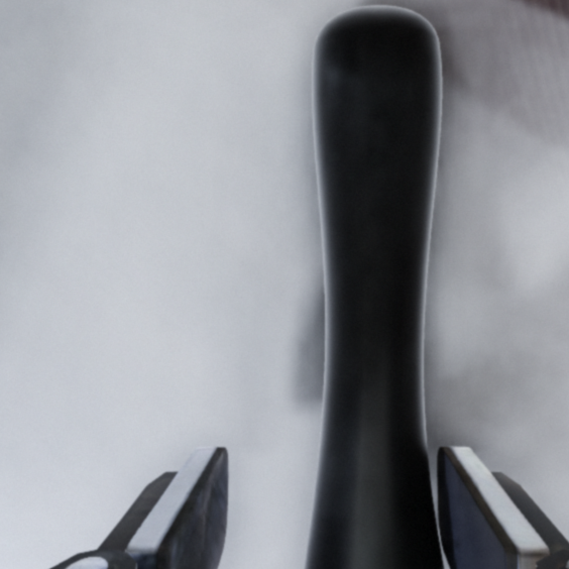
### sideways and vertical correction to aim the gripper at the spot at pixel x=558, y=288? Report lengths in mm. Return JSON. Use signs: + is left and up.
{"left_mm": -61, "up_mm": 44}

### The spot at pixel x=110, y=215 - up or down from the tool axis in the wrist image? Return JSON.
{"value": "up"}

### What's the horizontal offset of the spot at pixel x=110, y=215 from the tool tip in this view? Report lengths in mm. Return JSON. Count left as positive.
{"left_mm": 61}

